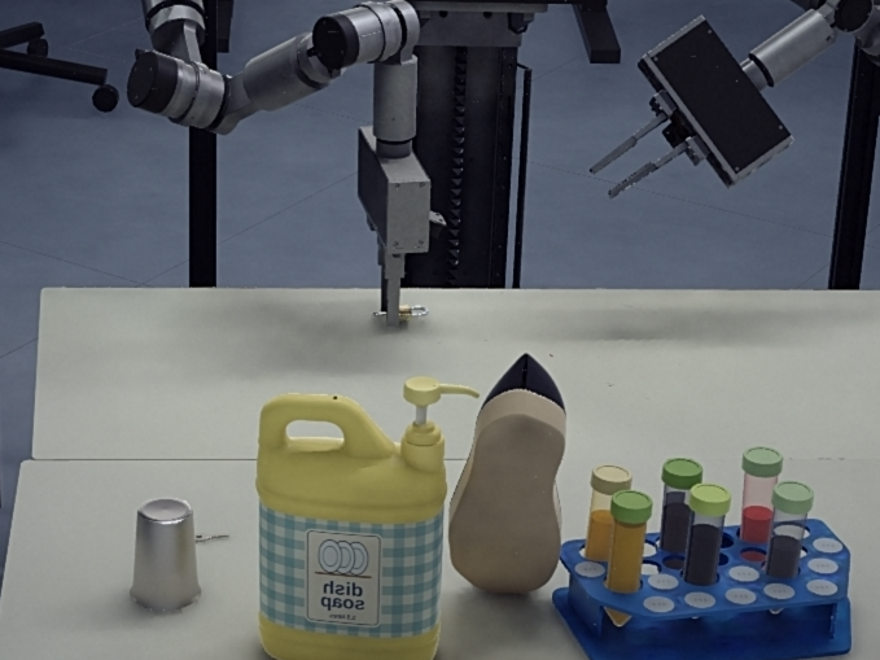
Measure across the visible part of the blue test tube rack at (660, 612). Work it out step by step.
Actual size ≈ 24.1 cm
Edges: (557, 612), (848, 586)
Size in the image = √((848 - 557)² + (612 - 586)²) = 292 px
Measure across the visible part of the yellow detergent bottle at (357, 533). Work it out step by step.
Actual size ≈ 14.5 cm
Edges: (259, 529), (443, 538)
Size in the image = √((443 - 259)² + (538 - 529)²) = 184 px
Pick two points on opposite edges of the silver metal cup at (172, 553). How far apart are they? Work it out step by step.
Actual size ≈ 5.0 cm
Edges: (135, 553), (195, 553)
Size in the image = 195 - 135 = 60 px
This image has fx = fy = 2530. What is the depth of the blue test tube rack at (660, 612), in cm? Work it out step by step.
Depth = focal length · actual size / size in the image = 2530 · 24.1 / 292 = 208.8 cm
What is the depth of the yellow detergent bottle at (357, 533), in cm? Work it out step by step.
Depth = focal length · actual size / size in the image = 2530 · 14.5 / 184 = 199.4 cm
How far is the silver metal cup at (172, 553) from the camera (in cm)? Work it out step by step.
Depth = focal length · actual size / size in the image = 2530 · 5.0 / 60 = 210.8 cm
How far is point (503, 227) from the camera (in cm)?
320.7
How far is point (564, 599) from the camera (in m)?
2.127
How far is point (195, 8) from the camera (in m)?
2.745
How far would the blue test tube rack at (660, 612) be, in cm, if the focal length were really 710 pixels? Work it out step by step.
Depth = focal length · actual size / size in the image = 710 · 24.1 / 292 = 58.6 cm
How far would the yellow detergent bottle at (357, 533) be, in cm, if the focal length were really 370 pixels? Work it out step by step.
Depth = focal length · actual size / size in the image = 370 · 14.5 / 184 = 29.2 cm
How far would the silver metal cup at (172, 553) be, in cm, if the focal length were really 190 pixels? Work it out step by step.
Depth = focal length · actual size / size in the image = 190 · 5.0 / 60 = 15.8 cm
